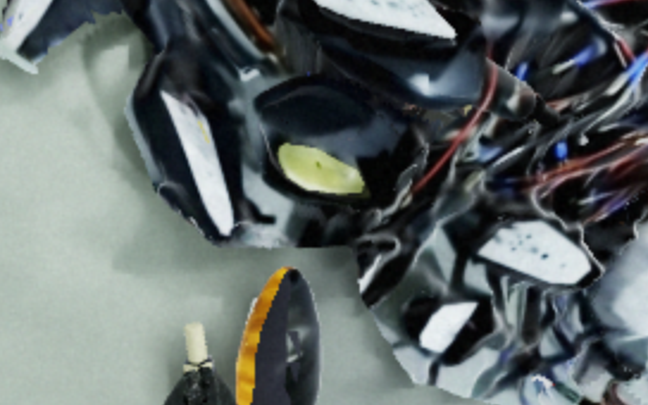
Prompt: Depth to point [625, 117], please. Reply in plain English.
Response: 12.2 in.

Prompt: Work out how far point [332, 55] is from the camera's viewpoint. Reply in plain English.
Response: 7.3 in from the camera.

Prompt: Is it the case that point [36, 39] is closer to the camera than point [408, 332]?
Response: Yes.

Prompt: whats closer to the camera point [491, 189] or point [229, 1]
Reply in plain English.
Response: The nearer one is point [229, 1].

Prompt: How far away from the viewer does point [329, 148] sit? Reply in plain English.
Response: Depth: 9.0 in.

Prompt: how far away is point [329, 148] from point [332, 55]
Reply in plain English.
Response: ~2.1 in

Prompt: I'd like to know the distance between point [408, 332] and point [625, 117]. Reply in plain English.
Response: Around 6.6 in, point to point.

